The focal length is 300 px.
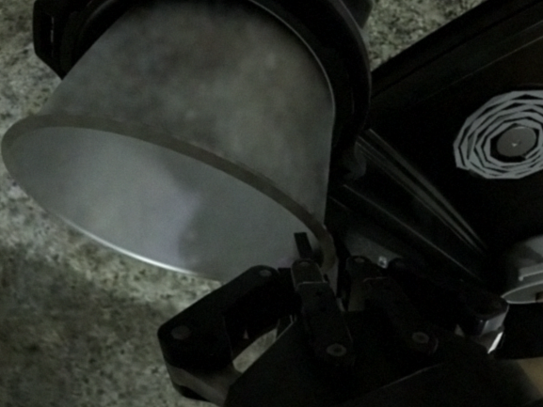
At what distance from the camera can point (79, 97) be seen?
0.280 feet

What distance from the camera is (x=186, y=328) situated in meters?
0.083

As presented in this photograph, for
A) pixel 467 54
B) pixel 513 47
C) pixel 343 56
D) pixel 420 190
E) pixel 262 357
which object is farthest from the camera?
pixel 420 190

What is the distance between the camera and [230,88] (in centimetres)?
10.0

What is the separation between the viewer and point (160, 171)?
0.857 feet

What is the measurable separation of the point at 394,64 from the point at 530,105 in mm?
182

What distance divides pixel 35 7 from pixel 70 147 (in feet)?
0.353

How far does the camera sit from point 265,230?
234 millimetres

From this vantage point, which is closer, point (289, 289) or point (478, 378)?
point (478, 378)

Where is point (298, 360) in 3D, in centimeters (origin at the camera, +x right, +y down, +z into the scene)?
(0.8, 4.3, 7.4)

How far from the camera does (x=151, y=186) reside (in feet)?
0.825

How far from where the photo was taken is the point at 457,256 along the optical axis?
51.0cm

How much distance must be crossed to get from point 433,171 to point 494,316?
38.3 centimetres

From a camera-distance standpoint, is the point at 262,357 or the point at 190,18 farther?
the point at 190,18

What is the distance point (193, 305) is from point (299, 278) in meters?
0.042

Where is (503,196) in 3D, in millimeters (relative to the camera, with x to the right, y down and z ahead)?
(413, -15, 417)

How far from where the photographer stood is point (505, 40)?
0.640ft

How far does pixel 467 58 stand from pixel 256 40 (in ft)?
0.819

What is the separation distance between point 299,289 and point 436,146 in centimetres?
35.9

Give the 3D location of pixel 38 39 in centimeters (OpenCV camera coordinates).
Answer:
(-17.2, -12.4, 14.8)

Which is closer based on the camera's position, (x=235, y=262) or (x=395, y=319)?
(x=395, y=319)

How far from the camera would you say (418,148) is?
37.7cm

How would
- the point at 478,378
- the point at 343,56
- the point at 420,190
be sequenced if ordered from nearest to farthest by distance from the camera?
the point at 478,378 → the point at 343,56 → the point at 420,190
